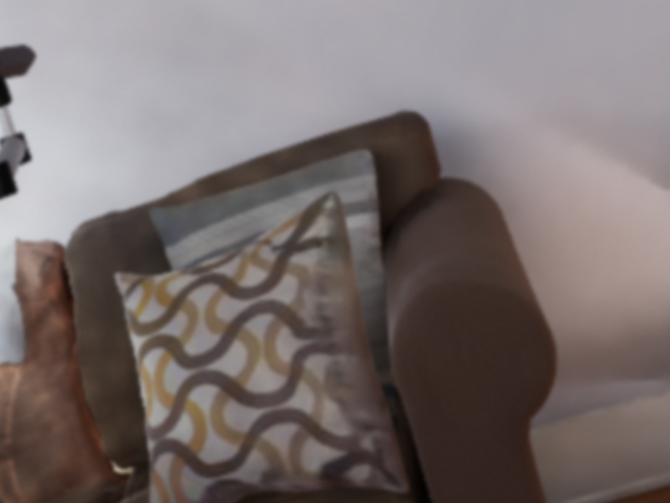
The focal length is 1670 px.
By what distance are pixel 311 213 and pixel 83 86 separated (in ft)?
2.826

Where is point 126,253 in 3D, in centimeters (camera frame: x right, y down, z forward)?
(-36.8, 0.4, 293.5)

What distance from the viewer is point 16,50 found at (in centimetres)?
221.1

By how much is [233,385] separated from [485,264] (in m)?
0.406

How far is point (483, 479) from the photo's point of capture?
2.328 metres

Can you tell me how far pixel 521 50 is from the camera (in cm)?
319.8

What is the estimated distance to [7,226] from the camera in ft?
10.628

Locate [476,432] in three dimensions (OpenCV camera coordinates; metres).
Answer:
(0.194, 0.248, 2.316)

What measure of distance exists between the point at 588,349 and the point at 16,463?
114.9 centimetres

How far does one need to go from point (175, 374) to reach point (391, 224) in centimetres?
65.1

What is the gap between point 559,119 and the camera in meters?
3.227

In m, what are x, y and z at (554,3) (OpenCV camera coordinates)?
(0.417, -0.471, 3.182)

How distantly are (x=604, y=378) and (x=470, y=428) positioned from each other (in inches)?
42.38

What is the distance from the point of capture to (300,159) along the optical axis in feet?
9.711

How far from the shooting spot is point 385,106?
10.540ft

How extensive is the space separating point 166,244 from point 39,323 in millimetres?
286

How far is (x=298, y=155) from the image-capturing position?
2969 millimetres

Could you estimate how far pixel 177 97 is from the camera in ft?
10.491

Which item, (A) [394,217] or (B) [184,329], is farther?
(A) [394,217]
